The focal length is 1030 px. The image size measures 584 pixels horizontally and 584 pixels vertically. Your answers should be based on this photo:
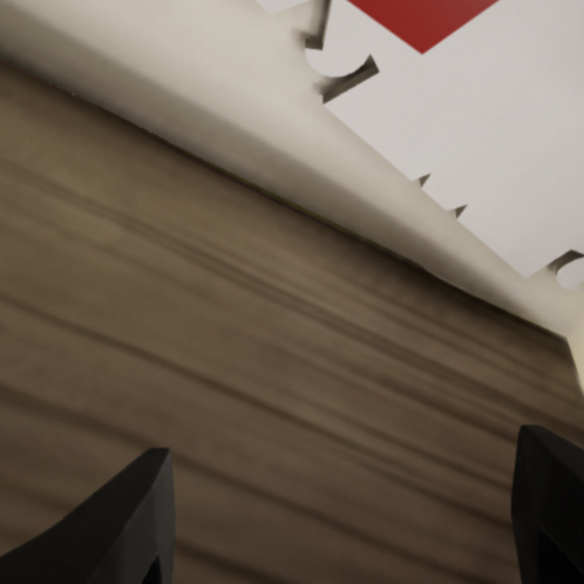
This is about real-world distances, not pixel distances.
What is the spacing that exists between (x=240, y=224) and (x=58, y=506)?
0.167 meters

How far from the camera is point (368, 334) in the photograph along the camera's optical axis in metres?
0.433

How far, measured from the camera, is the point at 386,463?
1.280 ft

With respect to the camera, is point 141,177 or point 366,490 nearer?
point 366,490

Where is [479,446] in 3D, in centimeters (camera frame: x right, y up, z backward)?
(7.9, -6.5, -43.3)

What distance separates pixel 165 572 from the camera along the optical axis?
0.424 ft

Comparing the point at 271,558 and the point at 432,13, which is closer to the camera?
the point at 271,558

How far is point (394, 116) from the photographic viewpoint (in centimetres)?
40.8

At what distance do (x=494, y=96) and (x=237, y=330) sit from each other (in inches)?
5.32

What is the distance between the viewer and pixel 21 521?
0.281 metres

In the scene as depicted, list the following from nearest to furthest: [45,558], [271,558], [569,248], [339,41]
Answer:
[45,558] < [271,558] < [339,41] < [569,248]

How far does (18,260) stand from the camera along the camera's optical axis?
0.346 metres

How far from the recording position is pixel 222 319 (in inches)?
15.19

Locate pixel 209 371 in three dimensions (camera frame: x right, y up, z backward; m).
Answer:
(-0.029, -0.028, -0.366)

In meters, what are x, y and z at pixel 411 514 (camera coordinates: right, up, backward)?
(0.044, -0.082, -0.381)

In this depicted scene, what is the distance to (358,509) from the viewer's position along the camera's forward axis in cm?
36.7

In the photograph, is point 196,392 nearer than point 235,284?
Yes

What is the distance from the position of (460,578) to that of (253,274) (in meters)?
0.140

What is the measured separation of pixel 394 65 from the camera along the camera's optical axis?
0.389 metres

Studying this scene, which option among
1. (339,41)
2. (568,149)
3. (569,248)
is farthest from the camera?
(569,248)

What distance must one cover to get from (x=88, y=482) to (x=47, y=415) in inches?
1.00

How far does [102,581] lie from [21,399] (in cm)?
22.8

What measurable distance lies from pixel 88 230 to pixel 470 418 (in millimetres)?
182
